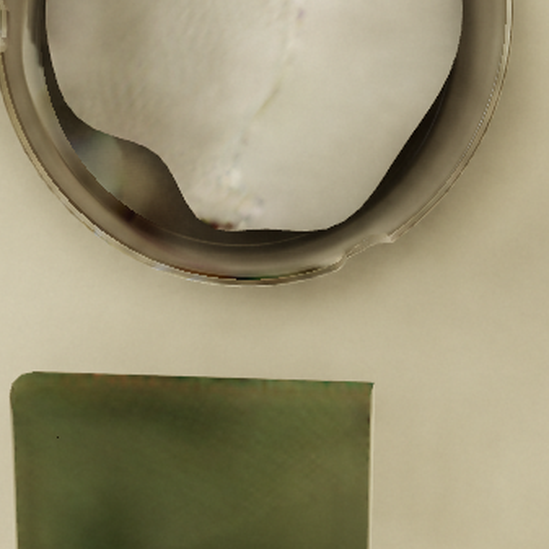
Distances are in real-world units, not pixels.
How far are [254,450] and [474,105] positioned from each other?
0.260 ft

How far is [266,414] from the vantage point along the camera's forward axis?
0.128 meters

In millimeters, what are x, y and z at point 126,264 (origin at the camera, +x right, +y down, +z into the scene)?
(-29, -2, 203)

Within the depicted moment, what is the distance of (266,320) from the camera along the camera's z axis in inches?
8.15

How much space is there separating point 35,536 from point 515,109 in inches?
4.89

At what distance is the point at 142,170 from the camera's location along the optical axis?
199mm

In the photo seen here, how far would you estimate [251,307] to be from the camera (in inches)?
8.13

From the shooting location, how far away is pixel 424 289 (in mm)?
209

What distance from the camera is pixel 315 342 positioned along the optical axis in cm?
20.8

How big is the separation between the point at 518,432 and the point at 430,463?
0.72 inches

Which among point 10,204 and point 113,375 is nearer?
point 113,375

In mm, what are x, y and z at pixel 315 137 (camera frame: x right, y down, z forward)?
(7, -24, 193)

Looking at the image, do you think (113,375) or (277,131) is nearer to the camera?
(113,375)

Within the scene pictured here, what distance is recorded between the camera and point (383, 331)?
0.686 ft

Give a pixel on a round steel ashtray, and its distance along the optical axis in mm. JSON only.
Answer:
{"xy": [175, 59], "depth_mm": 189}

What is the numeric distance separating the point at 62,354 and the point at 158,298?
0.072ft

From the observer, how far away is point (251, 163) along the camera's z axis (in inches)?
7.58
